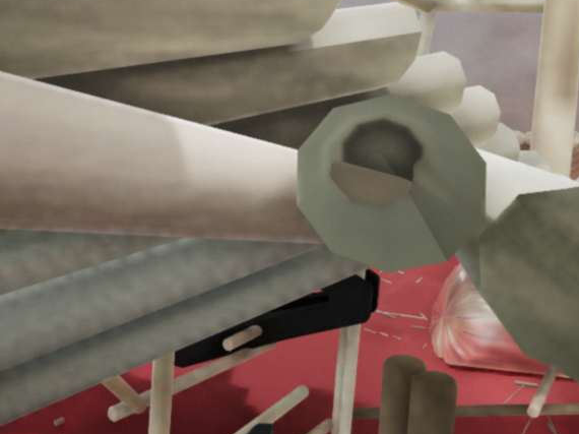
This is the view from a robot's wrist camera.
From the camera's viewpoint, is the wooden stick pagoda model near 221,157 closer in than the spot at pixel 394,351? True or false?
true
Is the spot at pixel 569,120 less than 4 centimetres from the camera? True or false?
false
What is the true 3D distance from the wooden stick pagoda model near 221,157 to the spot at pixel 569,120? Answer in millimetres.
63 millimetres
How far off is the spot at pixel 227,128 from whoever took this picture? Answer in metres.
0.038 metres
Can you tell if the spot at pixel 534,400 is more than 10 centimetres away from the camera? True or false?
true
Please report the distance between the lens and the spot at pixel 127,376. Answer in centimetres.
34.6 centimetres
